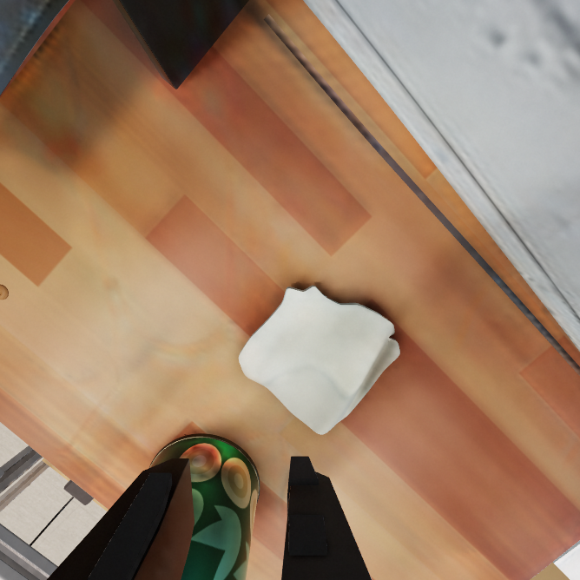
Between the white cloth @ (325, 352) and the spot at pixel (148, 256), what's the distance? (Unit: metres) 0.103 m
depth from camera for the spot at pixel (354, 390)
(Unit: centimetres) 13.6 cm
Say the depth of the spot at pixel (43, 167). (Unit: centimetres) 12.9 cm
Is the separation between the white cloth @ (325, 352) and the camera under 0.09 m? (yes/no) no
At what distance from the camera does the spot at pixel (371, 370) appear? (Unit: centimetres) 14.1 cm
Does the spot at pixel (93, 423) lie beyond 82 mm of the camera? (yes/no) yes
